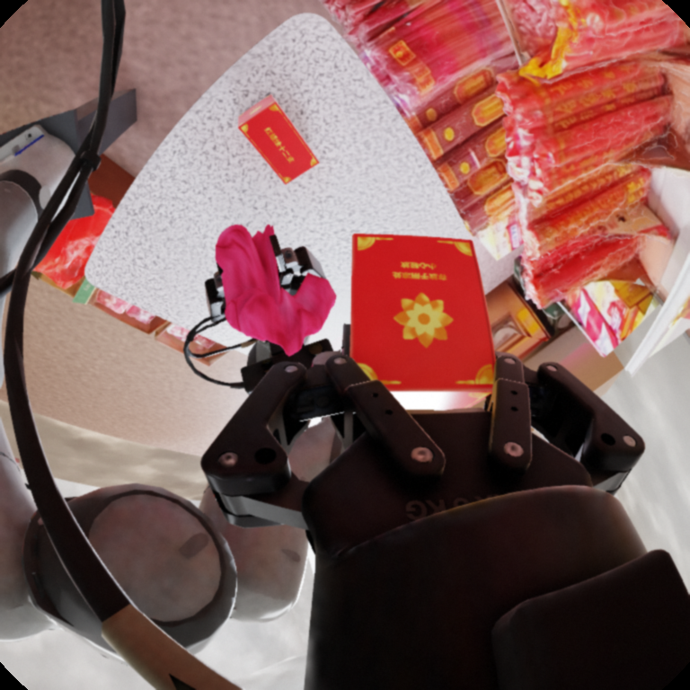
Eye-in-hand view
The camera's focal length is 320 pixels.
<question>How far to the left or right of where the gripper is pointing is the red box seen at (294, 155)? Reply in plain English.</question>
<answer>Around 0.120 m left.</answer>
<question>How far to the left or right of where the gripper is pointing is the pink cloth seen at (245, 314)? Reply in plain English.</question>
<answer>Around 0.103 m left.</answer>
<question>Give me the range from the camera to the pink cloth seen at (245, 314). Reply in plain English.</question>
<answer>Around 0.210 m.</answer>
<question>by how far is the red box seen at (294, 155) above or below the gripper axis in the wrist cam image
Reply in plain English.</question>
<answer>A correction of 0.131 m up.</answer>
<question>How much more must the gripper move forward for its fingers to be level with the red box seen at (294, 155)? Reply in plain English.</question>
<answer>0.336 m forward.</answer>
